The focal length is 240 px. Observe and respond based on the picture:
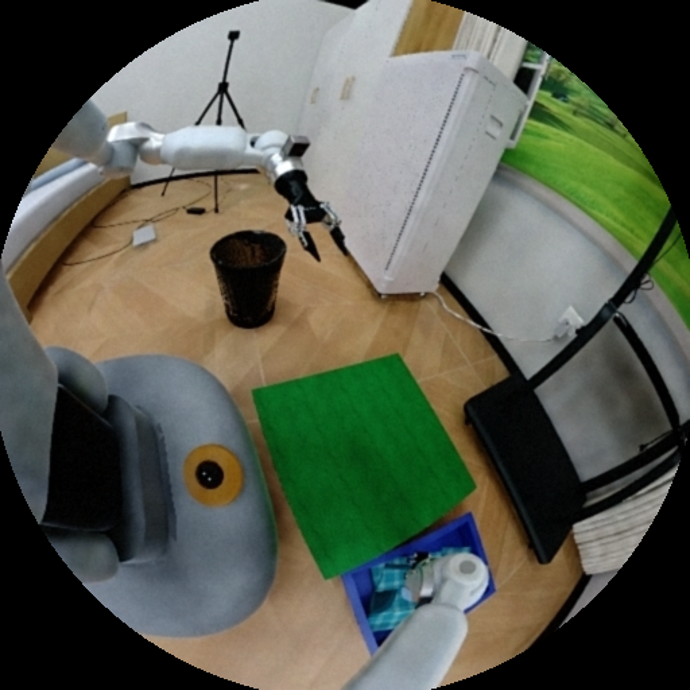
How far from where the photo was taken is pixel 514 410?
0.726m

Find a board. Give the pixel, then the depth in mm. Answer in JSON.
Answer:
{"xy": [351, 512], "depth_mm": 440}

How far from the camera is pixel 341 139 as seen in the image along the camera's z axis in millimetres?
1099

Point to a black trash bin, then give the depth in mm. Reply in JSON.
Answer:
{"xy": [240, 258], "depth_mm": 761}

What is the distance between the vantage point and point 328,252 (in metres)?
1.221

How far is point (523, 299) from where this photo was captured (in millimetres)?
868

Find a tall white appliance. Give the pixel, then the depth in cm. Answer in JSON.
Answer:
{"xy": [388, 220], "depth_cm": 83.3}

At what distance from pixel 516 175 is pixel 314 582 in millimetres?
1590

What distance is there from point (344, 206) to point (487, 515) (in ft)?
4.757

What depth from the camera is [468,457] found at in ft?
2.203

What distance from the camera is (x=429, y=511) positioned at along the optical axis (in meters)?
0.466

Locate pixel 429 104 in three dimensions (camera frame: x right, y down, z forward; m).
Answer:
(0.271, -0.773, 0.479)

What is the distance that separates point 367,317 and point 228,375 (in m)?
0.565

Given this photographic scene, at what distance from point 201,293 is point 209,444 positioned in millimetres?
744

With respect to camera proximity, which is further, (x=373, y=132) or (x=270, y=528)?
(x=373, y=132)

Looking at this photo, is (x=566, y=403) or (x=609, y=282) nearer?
(x=609, y=282)

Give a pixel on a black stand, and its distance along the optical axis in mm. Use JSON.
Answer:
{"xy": [519, 431], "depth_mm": 669}

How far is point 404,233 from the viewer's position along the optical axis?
0.789 meters

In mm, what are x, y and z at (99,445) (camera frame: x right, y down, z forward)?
(-273, 111, 156)

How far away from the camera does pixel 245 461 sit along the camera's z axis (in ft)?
1.071
